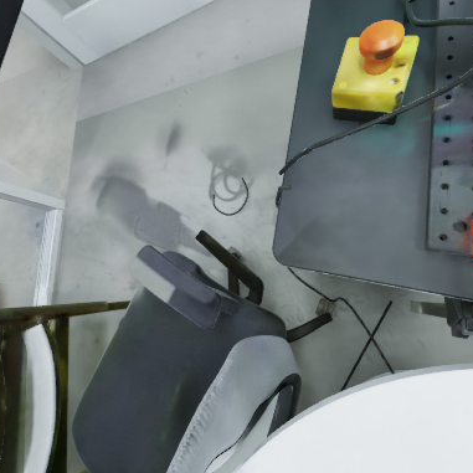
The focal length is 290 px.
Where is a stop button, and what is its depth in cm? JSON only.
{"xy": [363, 86], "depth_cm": 30.8}
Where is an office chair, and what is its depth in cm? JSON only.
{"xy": [211, 405], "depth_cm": 27.7}
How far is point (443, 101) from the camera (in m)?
0.32
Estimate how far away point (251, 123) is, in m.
1.36
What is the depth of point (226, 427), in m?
0.30
